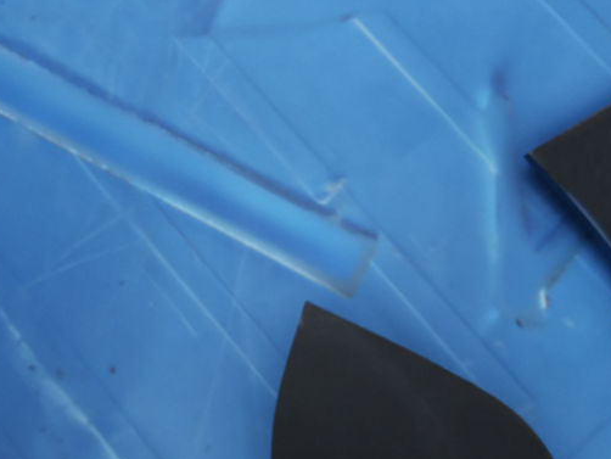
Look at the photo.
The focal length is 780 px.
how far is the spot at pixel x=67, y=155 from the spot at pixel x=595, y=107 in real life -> approximately 17.8 cm
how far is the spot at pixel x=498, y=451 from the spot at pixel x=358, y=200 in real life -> approximately 9.0 cm
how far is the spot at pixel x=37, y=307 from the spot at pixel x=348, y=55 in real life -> approximately 13.3 cm
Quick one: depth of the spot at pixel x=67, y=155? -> approximately 26.8 cm
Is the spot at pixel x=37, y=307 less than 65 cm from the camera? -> yes
